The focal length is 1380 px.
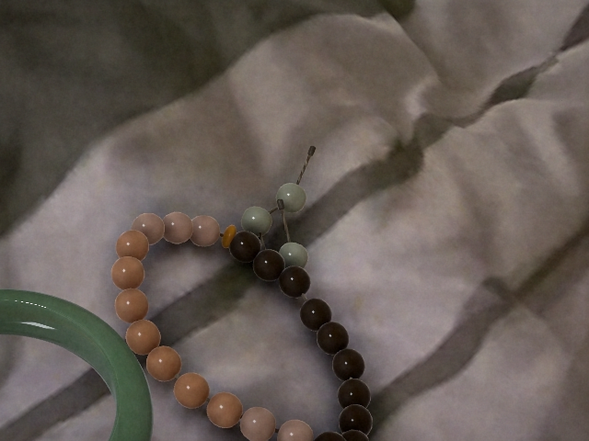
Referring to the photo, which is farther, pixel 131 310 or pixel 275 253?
pixel 275 253

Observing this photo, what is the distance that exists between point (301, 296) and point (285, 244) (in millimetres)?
15

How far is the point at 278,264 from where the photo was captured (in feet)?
1.147

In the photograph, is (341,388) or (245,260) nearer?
(341,388)

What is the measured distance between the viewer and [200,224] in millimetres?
349

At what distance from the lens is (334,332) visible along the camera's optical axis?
340 mm

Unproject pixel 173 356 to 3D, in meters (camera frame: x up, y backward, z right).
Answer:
(-0.032, -0.319, -0.028)

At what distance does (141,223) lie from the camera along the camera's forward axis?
0.339 meters

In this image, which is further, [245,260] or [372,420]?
[245,260]

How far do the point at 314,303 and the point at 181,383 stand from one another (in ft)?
0.148

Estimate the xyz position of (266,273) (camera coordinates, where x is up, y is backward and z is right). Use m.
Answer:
(-0.013, -0.349, -0.007)

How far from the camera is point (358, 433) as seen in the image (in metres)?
0.318

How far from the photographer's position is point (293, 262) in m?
0.354

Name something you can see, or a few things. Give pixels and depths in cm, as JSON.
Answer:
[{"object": "green bangle", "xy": [133, 416], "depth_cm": 30.3}]

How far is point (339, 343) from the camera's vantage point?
0.340 metres

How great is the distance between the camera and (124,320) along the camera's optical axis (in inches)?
12.85

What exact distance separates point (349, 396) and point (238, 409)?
0.097 ft
